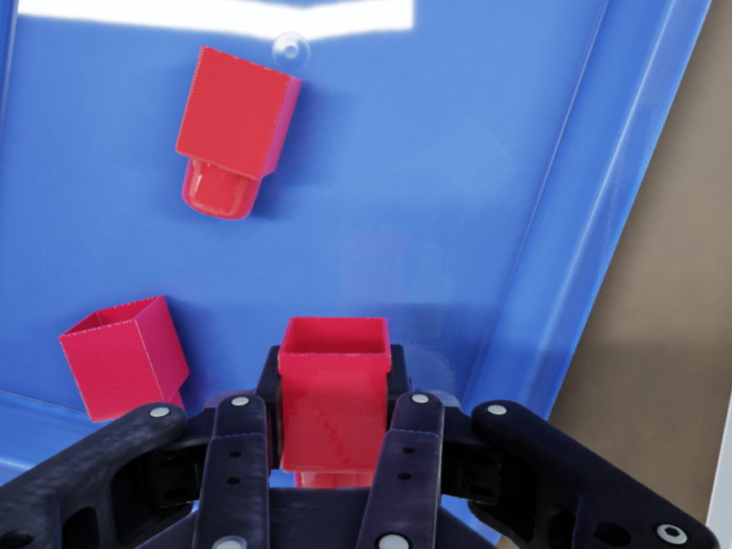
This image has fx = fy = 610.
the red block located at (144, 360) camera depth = 0.232 m.
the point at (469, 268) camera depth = 0.252 m.
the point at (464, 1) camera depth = 0.225 m.
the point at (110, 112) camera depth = 0.240 m.
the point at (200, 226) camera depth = 0.251 m.
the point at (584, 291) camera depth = 0.223 m.
